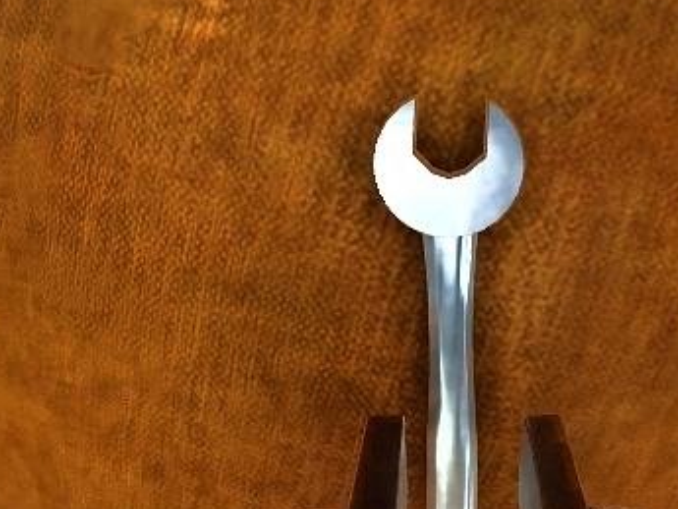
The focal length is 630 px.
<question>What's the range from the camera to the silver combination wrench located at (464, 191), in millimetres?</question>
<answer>~114 mm</answer>
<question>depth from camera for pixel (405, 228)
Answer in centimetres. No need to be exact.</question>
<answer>~12 cm</answer>
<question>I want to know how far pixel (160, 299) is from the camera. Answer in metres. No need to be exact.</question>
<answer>~0.14 m</answer>
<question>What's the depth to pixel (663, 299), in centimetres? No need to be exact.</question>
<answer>~12 cm</answer>
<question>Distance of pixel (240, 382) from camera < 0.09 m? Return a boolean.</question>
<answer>false</answer>
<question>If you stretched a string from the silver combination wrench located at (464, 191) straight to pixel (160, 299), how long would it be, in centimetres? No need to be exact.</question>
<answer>~7 cm</answer>
